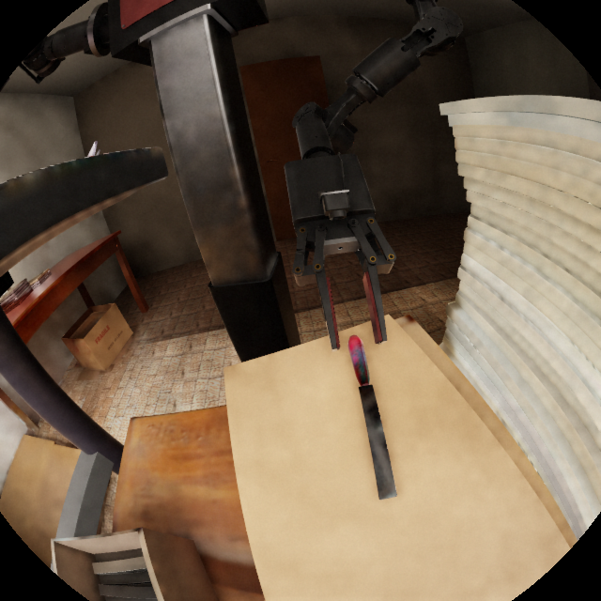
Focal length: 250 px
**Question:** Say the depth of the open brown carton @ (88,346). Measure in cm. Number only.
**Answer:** 135

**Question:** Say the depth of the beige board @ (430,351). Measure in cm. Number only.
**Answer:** 24

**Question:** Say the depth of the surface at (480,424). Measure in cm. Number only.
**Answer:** 15

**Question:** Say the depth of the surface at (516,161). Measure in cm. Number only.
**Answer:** 12

